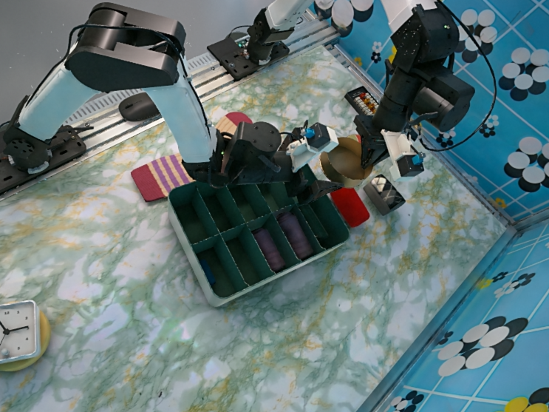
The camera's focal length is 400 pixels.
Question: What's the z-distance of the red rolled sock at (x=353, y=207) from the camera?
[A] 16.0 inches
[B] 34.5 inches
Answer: [B]

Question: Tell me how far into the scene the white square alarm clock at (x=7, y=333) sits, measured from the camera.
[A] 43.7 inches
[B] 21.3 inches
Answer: [B]

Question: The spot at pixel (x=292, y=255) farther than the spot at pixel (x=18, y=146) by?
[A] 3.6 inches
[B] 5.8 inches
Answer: [B]

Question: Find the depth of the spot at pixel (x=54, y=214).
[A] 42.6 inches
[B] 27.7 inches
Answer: [B]

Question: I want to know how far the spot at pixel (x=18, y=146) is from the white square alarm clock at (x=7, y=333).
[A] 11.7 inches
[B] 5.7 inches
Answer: [A]

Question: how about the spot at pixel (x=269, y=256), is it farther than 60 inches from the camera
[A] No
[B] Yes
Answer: [A]

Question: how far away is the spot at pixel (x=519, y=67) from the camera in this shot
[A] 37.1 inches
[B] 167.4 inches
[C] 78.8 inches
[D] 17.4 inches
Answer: [A]

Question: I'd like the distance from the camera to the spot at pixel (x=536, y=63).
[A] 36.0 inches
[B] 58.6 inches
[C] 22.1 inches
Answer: [A]

